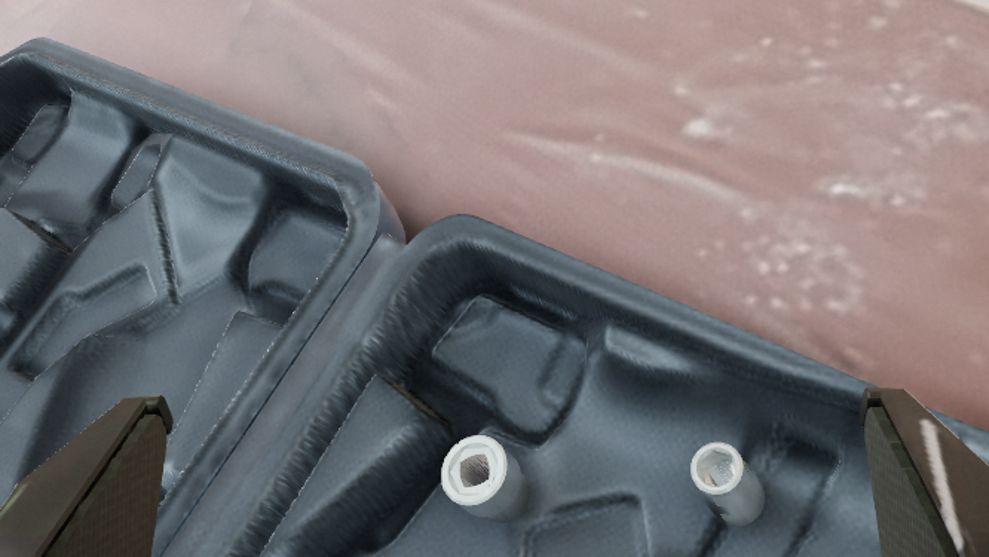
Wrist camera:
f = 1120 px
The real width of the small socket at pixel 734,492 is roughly 0.013 m.
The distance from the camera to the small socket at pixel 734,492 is 0.234 m.
